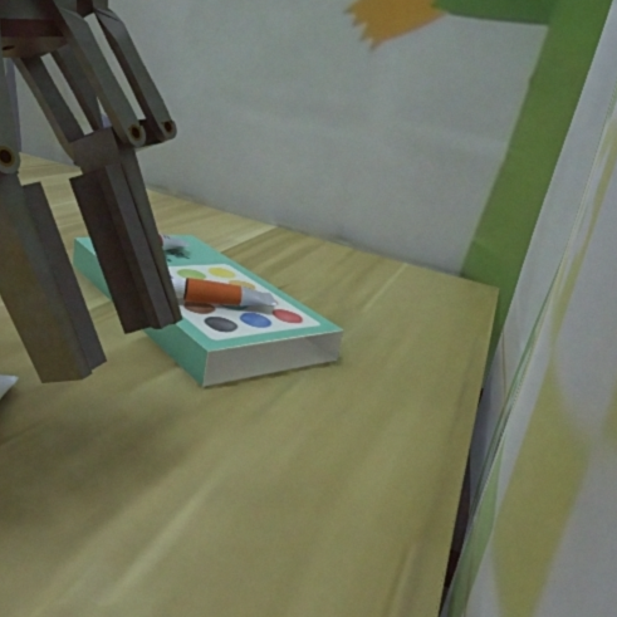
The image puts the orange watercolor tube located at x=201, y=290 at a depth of 36.0 cm.
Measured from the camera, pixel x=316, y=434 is 30.4 cm away.
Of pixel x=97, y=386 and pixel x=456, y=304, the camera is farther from pixel x=456, y=304.
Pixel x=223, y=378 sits 33.2 cm from the camera.
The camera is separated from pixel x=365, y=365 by 38.5 cm.
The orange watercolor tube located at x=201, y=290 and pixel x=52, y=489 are 15.0 cm apart.
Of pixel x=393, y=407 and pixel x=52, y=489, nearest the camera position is pixel x=52, y=489.
